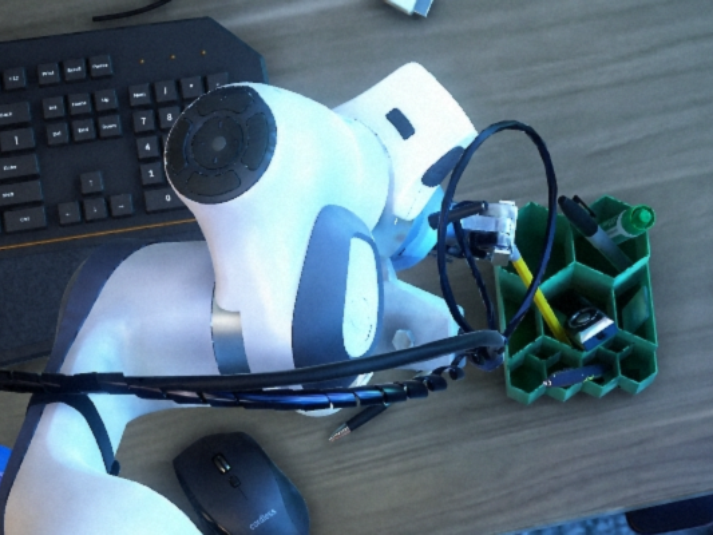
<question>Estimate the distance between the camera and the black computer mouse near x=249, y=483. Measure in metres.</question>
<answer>About 2.00m.</answer>
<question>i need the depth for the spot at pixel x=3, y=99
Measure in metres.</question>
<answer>About 2.05m.</answer>
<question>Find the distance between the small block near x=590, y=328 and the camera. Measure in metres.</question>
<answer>About 1.98m.</answer>
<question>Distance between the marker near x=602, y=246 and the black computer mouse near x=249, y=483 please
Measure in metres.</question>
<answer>About 0.29m.</answer>
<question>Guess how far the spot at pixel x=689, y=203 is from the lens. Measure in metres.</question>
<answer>About 2.07m.</answer>
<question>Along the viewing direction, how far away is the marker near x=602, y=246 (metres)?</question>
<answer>About 2.00m.</answer>
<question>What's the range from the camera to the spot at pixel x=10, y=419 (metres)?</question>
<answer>About 2.05m.</answer>
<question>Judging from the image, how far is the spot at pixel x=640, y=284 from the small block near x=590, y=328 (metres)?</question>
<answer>About 0.09m.</answer>
